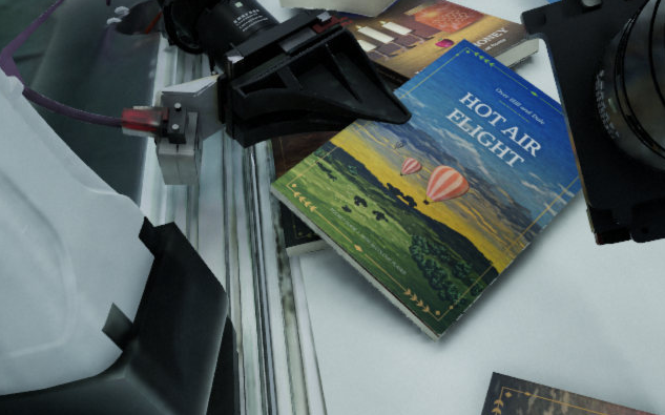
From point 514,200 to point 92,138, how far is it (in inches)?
15.33

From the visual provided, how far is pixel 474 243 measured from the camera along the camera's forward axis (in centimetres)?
41.4

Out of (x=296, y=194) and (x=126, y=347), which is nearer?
(x=126, y=347)

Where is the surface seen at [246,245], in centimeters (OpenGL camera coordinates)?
(-6.3, -2.8, -47.2)

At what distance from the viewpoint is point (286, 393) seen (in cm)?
39.6

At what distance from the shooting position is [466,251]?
1.344ft

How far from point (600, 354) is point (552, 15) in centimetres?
21.4

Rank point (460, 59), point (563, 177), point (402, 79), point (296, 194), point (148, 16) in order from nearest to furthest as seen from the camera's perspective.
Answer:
point (296, 194) → point (563, 177) → point (460, 59) → point (402, 79) → point (148, 16)

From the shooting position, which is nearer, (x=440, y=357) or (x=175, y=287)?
(x=175, y=287)

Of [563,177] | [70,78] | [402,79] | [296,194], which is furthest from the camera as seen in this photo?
[70,78]

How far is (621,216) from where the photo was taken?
0.763 feet

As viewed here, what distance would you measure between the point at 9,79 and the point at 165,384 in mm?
105

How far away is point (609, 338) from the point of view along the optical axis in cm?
37.1

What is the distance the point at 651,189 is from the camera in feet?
0.753

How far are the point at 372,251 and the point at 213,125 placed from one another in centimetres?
16.3

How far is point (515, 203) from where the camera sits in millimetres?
434

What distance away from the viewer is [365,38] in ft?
2.070

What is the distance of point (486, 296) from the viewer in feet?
1.332

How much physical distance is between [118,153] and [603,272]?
411mm

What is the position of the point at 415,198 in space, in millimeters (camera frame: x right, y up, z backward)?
(55, 6, -428)

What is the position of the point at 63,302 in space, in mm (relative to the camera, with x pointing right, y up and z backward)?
(-77, -27, -185)

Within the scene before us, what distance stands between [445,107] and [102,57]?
433 millimetres

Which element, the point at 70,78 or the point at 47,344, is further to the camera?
the point at 70,78
